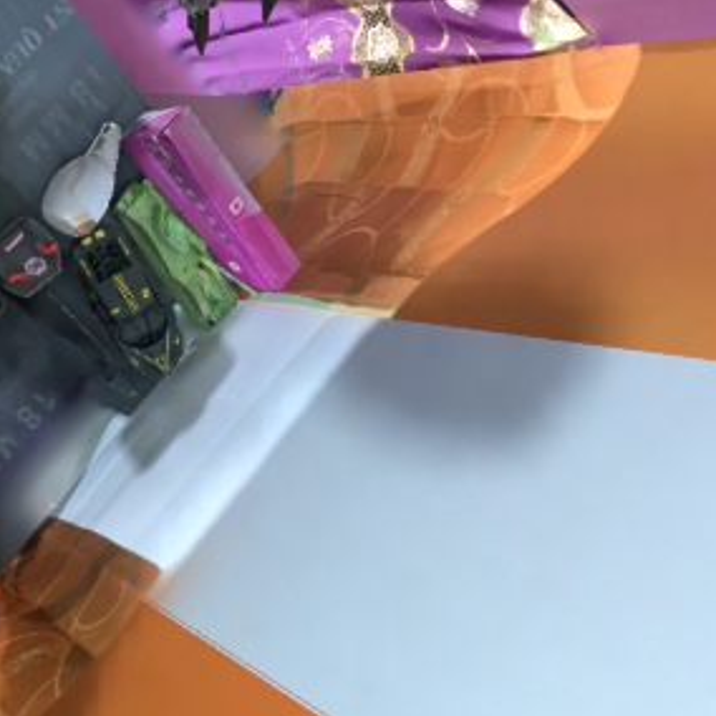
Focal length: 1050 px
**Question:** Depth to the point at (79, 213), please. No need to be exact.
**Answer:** 1.3 meters

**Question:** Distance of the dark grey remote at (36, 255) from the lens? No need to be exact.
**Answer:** 1.3 meters

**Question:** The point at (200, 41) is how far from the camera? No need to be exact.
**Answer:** 1.1 meters

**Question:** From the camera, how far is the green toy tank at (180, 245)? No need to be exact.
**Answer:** 1.3 meters

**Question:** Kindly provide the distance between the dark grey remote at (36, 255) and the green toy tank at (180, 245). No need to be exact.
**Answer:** 0.2 meters

